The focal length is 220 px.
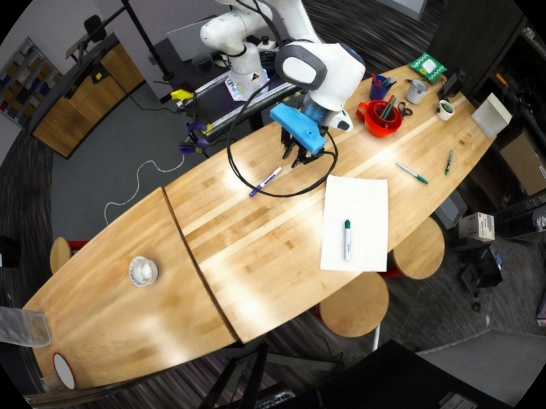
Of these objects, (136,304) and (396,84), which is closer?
(136,304)

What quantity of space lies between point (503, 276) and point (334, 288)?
1.76 m

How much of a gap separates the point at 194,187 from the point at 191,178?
38 millimetres

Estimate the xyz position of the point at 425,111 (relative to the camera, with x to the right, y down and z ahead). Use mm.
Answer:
(668, -407, 727)

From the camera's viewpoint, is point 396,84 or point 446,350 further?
point 446,350

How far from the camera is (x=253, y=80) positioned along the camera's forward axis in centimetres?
74.3

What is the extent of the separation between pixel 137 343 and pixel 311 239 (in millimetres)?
720

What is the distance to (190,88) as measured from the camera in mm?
852

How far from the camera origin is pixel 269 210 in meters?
0.66

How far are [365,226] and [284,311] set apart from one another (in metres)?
0.35

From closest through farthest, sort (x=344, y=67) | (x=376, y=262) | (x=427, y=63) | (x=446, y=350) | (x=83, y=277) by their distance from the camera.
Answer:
(x=344, y=67) → (x=376, y=262) → (x=83, y=277) → (x=427, y=63) → (x=446, y=350)

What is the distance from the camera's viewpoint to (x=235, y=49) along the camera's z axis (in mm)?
578

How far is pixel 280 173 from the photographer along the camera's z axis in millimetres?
694

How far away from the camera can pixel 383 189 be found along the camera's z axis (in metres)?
0.64

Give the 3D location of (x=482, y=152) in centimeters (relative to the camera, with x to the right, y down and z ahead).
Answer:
(96.8, -24.0, 65.0)

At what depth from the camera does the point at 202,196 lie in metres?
0.69

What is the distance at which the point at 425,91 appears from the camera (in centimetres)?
65.0
